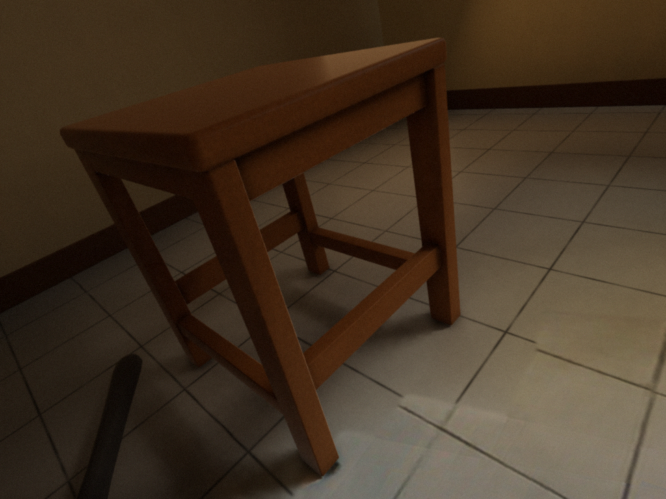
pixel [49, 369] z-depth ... 85 cm.
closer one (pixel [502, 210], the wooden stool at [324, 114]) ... The wooden stool at [324, 114].
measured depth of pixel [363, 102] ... 43 cm.
